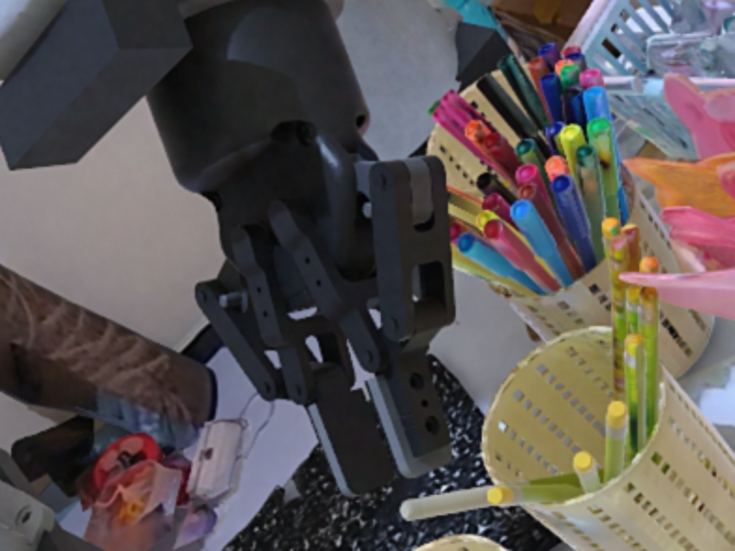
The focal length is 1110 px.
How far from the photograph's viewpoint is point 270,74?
384mm

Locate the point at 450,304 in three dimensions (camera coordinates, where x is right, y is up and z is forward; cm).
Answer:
(2.9, -1.0, 37.8)

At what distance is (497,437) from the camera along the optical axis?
1.538 ft

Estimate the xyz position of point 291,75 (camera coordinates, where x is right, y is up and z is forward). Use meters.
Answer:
(-0.025, 0.067, 0.386)

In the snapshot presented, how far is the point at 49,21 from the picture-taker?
0.37 metres

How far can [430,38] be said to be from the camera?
77.8cm

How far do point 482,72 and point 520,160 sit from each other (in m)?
0.35

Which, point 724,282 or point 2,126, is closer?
point 724,282

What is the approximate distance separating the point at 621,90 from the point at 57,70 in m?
0.28

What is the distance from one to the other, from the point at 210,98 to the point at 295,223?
0.05 metres

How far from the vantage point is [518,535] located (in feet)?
1.77

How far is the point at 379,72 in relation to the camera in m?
0.74

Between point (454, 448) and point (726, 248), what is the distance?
0.852 ft

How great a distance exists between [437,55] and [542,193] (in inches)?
13.57

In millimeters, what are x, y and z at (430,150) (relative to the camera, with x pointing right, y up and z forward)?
(35, 68, 606)

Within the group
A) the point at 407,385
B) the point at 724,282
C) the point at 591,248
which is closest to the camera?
the point at 724,282

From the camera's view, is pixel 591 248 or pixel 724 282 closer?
pixel 724 282

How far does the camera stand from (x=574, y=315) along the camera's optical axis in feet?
1.64

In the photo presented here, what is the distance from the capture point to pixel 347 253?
38.7cm

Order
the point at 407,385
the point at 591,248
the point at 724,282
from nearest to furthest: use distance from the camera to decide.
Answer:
the point at 724,282, the point at 407,385, the point at 591,248

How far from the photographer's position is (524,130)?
526 mm

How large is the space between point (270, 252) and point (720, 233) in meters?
0.16
